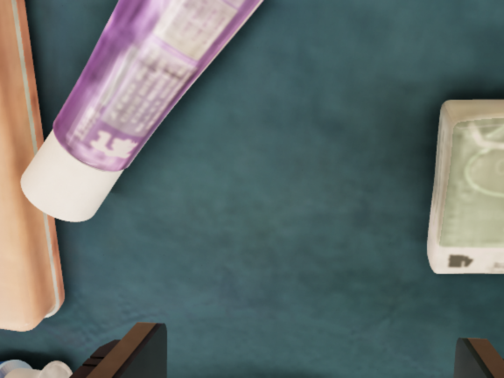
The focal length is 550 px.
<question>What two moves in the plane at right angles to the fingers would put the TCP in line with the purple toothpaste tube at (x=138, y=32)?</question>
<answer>63 millimetres to the left, 96 millimetres up.</answer>
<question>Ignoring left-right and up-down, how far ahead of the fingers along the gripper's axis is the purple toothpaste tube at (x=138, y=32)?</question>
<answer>About 60 millimetres.</answer>
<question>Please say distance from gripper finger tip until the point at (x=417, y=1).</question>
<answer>About 139 millimetres.</answer>
